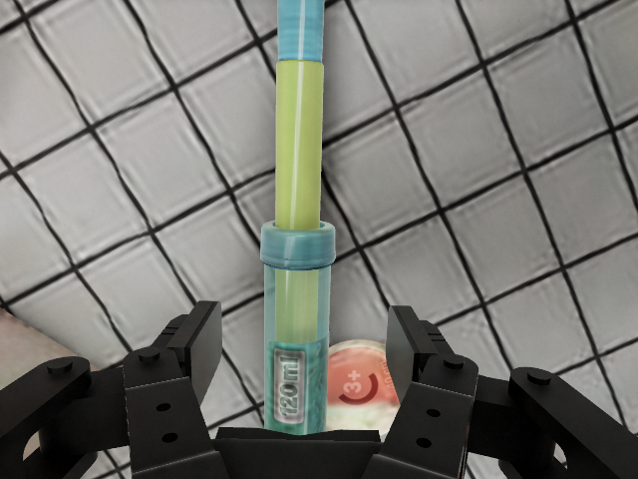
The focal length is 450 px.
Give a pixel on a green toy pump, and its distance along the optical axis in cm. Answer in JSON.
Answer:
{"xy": [292, 368], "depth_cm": 17.3}

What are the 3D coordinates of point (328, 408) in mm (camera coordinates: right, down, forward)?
(4, 79, 208)

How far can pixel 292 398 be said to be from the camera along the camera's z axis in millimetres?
176

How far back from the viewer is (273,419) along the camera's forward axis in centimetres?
18.1

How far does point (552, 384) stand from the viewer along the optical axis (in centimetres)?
10.2

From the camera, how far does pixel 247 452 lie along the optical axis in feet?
0.26

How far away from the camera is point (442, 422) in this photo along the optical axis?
7.9cm

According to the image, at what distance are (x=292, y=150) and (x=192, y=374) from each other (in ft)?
0.27

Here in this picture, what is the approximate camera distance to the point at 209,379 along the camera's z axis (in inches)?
5.46

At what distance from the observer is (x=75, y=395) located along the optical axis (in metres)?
0.10

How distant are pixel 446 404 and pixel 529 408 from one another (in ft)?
0.09

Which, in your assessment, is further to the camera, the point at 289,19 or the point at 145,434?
the point at 289,19

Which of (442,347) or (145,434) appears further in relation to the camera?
(442,347)

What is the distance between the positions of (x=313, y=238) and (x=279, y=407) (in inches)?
2.78

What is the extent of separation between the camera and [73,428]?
10.0cm

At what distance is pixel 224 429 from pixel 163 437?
15 millimetres

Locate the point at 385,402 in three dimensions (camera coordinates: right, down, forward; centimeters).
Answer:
(3.1, 7.6, 20.8)
